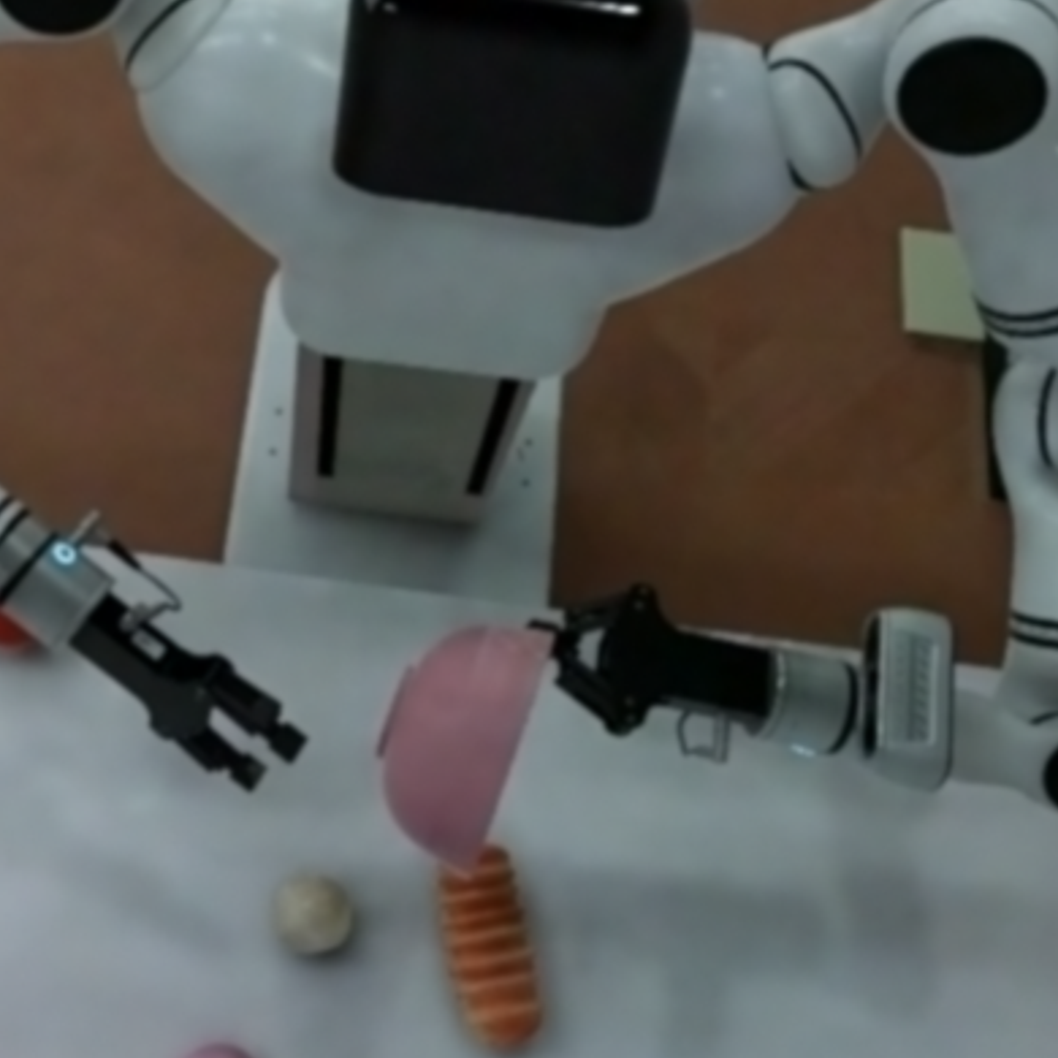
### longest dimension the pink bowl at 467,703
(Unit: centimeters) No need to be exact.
13 centimeters

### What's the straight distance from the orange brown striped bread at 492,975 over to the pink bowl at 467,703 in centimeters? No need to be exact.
35 centimeters

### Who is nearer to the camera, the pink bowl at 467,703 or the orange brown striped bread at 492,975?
The pink bowl

